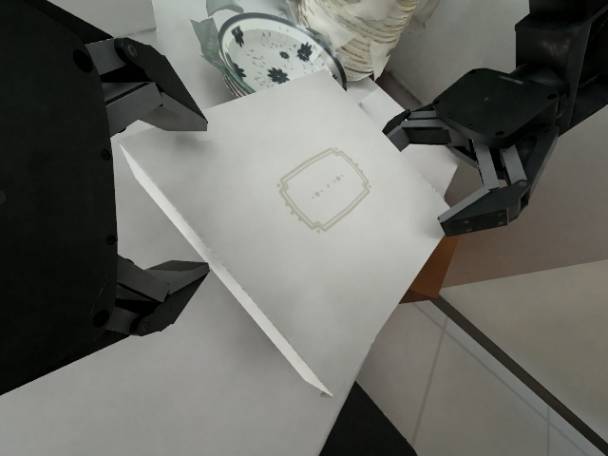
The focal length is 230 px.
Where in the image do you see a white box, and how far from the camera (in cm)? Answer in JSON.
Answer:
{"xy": [309, 159], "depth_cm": 18.2}

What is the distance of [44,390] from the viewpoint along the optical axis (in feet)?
0.579

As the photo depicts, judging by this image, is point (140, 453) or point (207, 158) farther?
point (140, 453)

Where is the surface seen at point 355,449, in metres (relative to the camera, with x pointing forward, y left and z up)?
(0.706, -0.161, -0.678)

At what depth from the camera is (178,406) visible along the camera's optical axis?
199 mm

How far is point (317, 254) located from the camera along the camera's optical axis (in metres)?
0.155

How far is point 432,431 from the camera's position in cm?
102.1

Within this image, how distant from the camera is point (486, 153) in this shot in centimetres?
17.2

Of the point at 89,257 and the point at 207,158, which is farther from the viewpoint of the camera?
the point at 207,158

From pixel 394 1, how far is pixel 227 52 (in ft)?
0.864

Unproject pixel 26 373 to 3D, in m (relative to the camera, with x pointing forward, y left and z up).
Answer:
(0.051, 0.060, -0.031)

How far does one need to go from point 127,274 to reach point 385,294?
0.147 metres

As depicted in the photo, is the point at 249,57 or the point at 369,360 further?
the point at 369,360

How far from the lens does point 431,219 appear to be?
0.675ft

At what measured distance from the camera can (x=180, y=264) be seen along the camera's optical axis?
0.144 m

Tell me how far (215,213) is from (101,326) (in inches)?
3.27

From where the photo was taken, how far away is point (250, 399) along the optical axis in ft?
0.714

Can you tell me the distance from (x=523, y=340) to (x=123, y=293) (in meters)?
1.606
